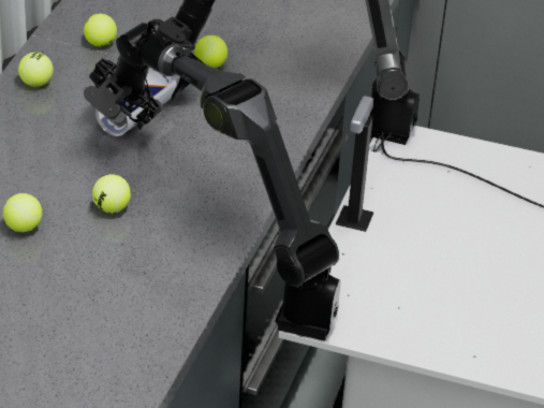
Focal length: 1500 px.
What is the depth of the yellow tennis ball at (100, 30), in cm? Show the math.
Actual span ≈ 6.7 cm
Edge pixels: (83, 30), (116, 30)
Span in the image = 116 − 83 = 33 px
Distance from the camera = focal length × actual span / span in the image = 1500 × 6.7 / 33 = 304.5 cm
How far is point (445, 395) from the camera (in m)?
2.734
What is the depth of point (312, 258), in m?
2.483
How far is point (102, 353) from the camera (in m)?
2.381
